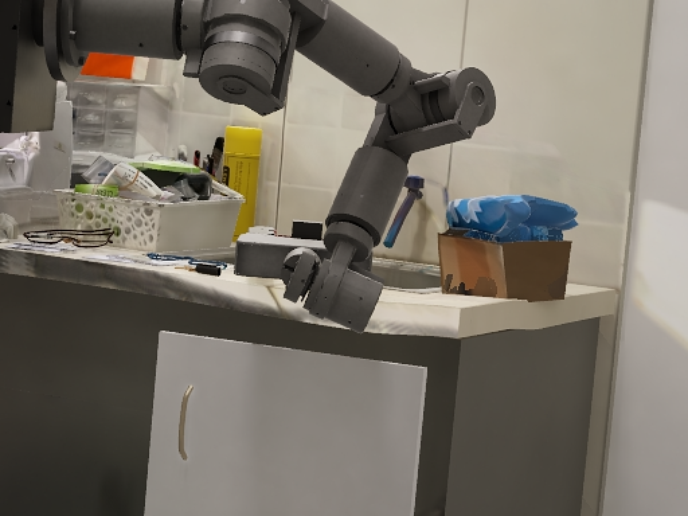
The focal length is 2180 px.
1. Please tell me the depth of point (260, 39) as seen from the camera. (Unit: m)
roughly 2.47 metres
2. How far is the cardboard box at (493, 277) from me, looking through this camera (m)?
roughly 3.02 metres
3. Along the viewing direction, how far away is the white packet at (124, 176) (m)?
roughly 3.31 metres
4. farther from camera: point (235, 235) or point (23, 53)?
point (235, 235)
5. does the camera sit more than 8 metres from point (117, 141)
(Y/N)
N
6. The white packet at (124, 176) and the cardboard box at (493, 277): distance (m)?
roughly 0.63 metres
